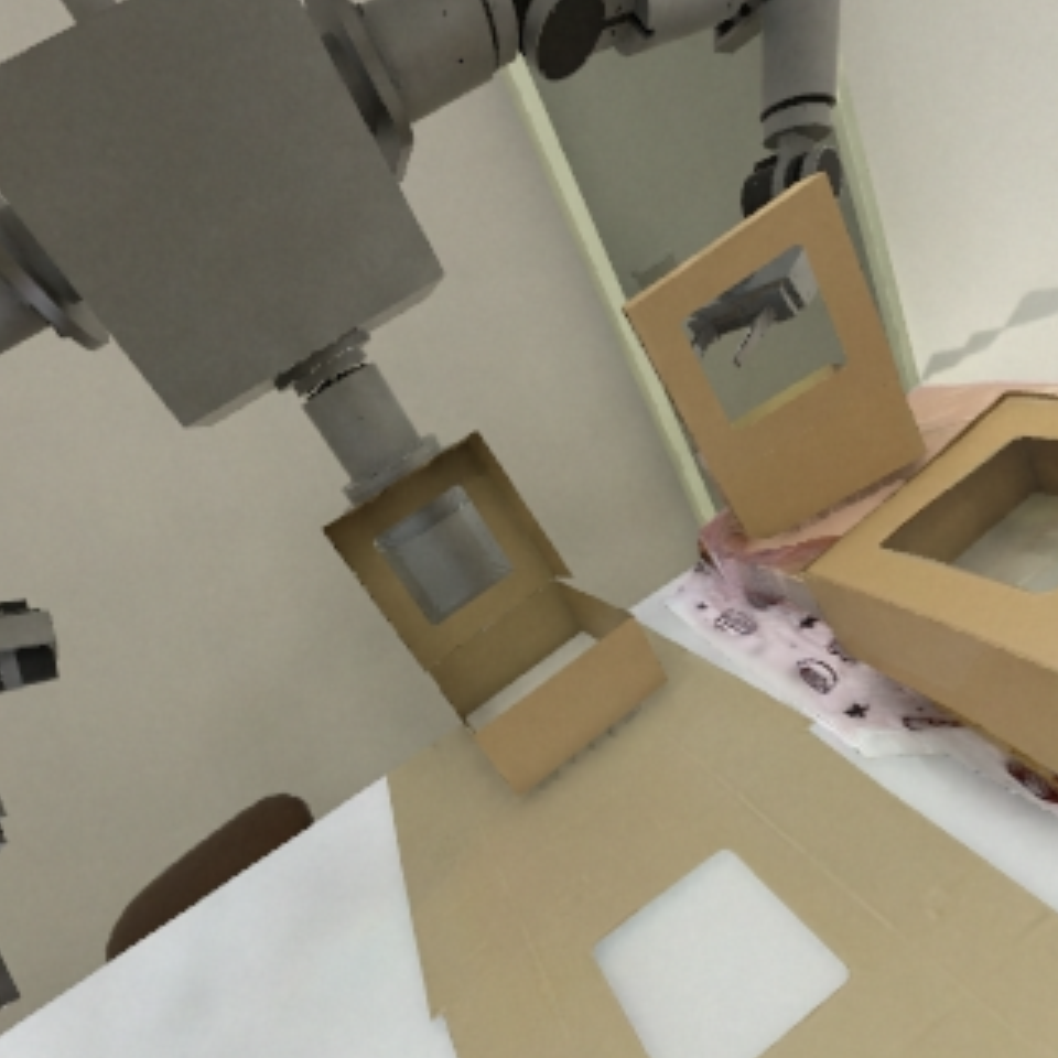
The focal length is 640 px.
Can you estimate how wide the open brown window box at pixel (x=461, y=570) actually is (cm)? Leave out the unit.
16.8

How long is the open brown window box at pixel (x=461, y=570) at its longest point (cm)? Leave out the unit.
29.5

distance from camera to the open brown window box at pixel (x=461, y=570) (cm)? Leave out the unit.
61.4

